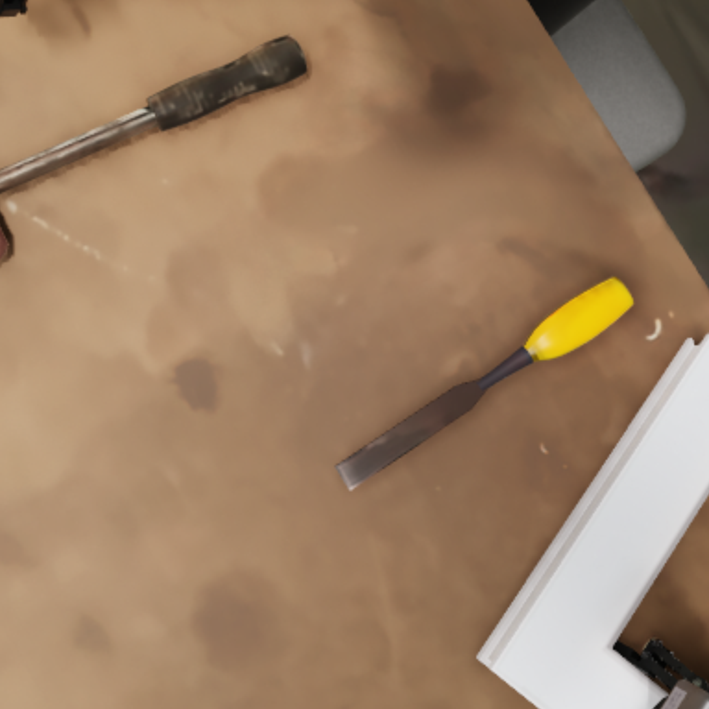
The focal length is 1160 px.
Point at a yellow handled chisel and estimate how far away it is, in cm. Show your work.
Location: (606, 298)
Endpoints: (337, 470), (627, 289)
Span in the image = √((627 − 337)² + (470 − 289)²) = 342 px
Actual span ≈ 23.9 cm
Depth = focal length × actual span / span in the image = 1160 × 23.9 / 342 = 81.1 cm
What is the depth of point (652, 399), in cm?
82.6
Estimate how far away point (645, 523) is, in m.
0.780
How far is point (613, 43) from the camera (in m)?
1.451
